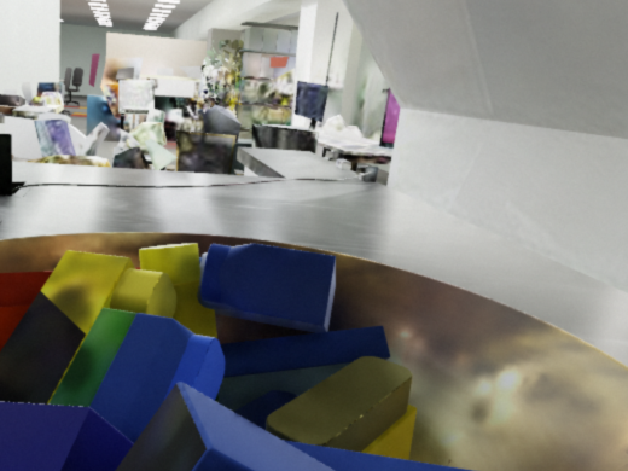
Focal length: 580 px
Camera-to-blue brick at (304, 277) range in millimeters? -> 265
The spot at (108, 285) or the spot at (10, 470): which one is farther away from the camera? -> spot at (108, 285)
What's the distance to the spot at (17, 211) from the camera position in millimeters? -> 724
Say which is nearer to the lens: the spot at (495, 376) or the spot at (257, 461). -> spot at (257, 461)
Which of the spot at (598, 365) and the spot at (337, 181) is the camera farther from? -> spot at (337, 181)
